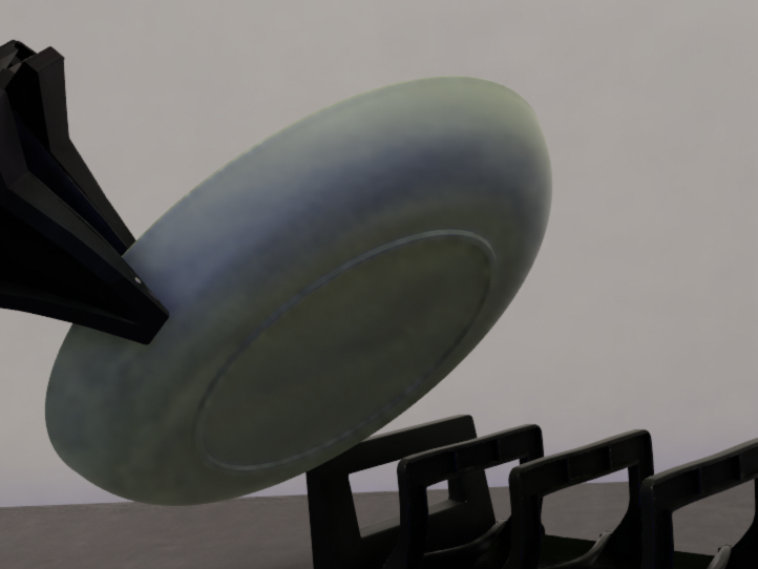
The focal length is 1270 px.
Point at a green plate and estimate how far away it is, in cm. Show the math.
Location: (234, 397)
Edge pixels: (72, 469), (539, 119)
Size in pixels = sqrt((539 - 72)**2 + (469 - 119)**2) = 584 px
True size ~ 18.3 cm
Distance = focal length * true size / size in pixels = 1270 * 18.3 / 584 = 39.8 cm
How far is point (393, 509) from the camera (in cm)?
80.1
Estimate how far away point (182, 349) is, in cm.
36.3
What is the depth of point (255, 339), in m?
0.374
